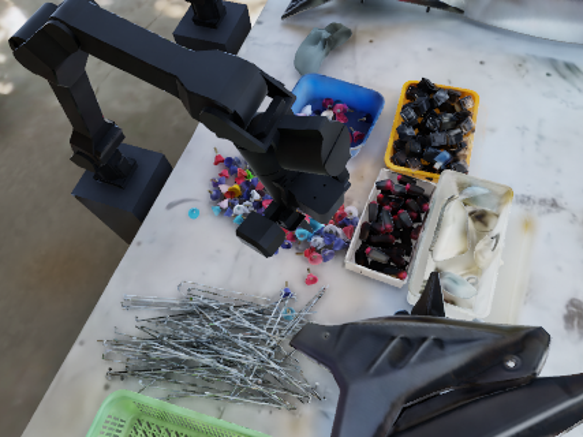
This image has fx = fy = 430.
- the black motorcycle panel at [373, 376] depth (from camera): 56 cm
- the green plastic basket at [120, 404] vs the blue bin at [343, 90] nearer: the green plastic basket
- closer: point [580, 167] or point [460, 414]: point [460, 414]
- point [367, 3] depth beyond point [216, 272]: 26 cm
